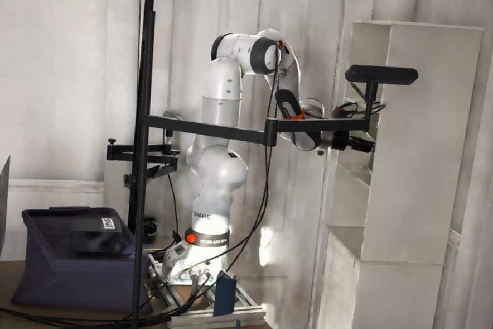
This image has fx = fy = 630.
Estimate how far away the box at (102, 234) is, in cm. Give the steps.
Actual size ≈ 12.7 cm
Endpoints: (71, 234), (121, 234)
Size in pixels = 121 − 71 = 50 px
Depth = focal length × actual size / size in pixels = 630 × 12.7 / 50 = 160.0 cm
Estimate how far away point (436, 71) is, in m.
1.96
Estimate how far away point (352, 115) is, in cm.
224.2
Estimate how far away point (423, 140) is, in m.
2.01
